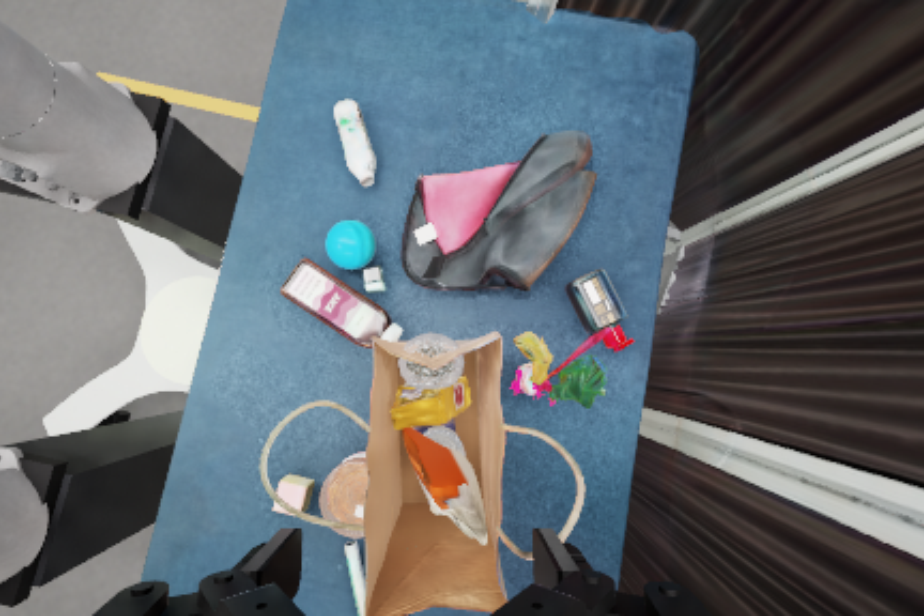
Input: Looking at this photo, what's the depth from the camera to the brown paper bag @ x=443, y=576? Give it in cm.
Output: approx. 36.1 cm
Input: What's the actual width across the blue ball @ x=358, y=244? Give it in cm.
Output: approx. 6.2 cm
